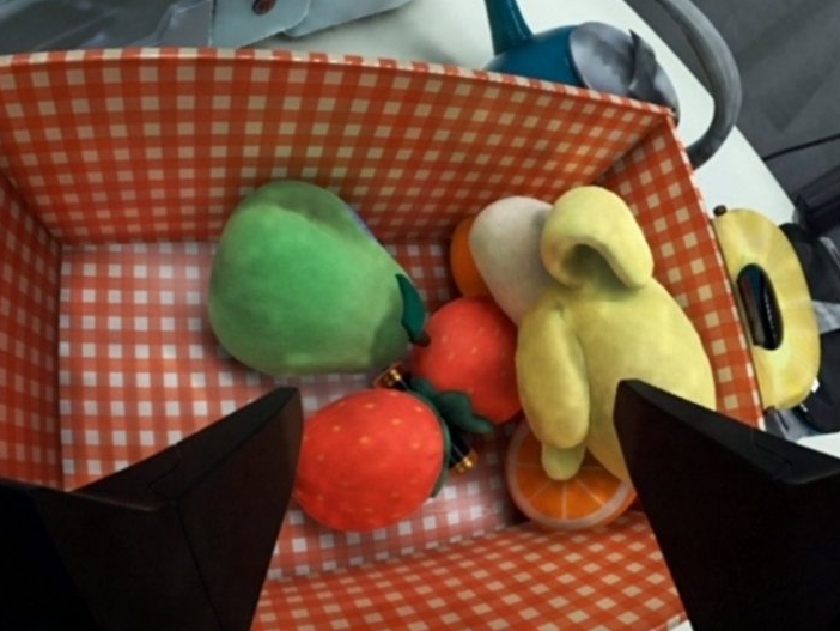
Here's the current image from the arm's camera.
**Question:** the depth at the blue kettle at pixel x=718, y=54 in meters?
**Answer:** 0.193 metres.

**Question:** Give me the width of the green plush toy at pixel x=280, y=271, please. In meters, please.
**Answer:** 0.063 metres.

